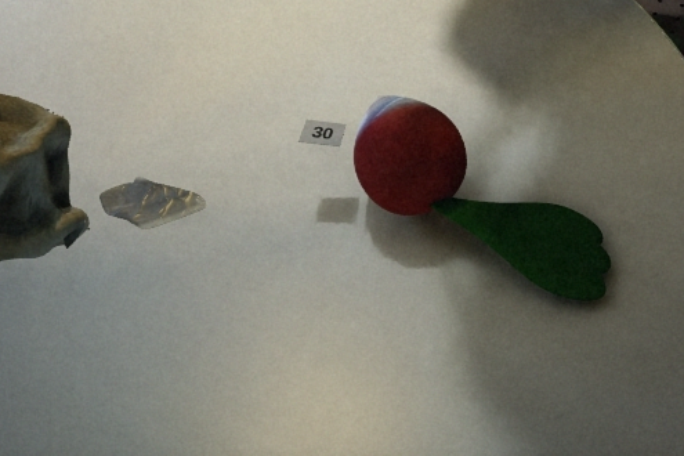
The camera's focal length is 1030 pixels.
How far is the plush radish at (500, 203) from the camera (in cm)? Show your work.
Actual size ≈ 18.2 cm
Opposite edges: (358, 132), (610, 258)
Size in the image = √((610 - 358)² + (258 - 132)²) = 282 px
Depth = focal length × actual size / size in the image = 1030 × 18.2 / 282 = 66.5 cm
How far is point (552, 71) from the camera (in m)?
0.803
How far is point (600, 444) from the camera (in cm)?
57.8
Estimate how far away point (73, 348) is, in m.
0.626
